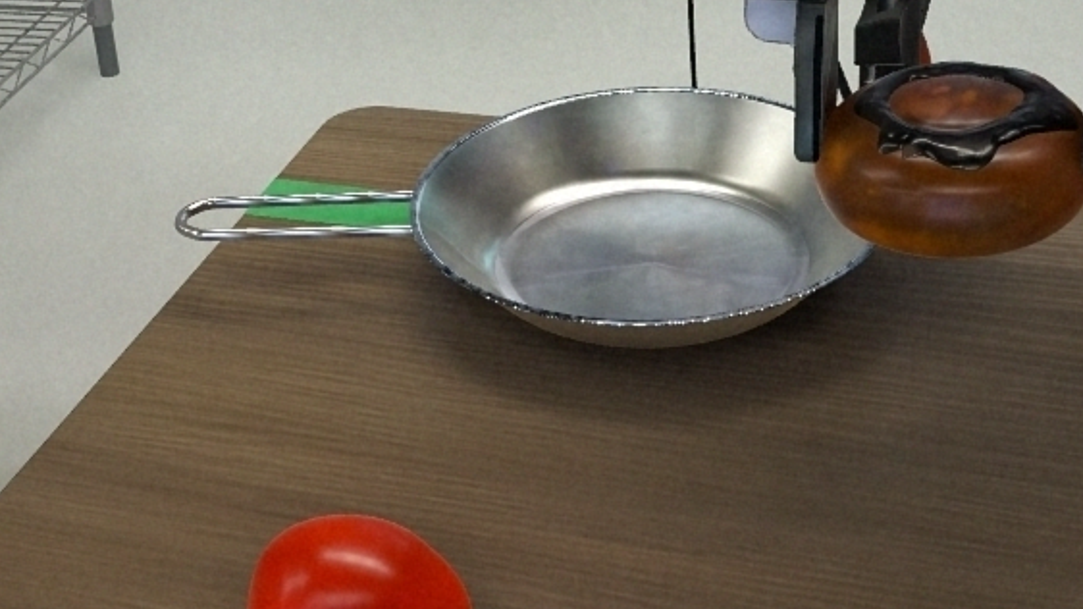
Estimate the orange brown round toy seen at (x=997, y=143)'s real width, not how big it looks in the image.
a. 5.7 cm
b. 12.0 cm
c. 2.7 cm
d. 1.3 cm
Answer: a. 5.7 cm
